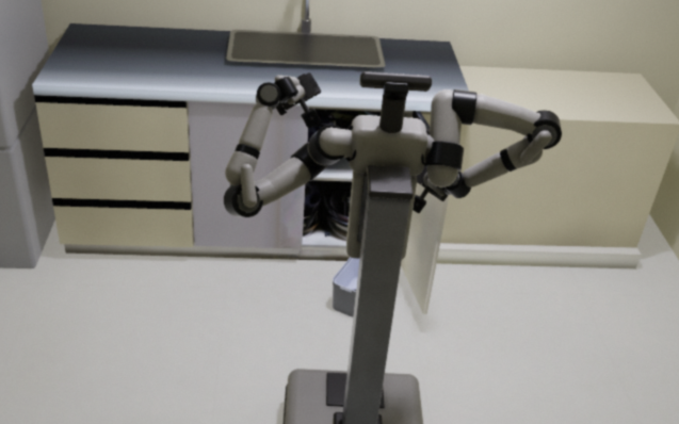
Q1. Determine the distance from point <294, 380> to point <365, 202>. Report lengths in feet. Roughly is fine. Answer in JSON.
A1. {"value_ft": 3}

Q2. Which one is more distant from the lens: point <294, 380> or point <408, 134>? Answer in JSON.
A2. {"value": "point <294, 380>"}

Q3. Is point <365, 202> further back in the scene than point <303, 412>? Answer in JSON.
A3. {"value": false}

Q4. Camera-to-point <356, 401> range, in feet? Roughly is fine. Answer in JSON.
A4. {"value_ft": 8}

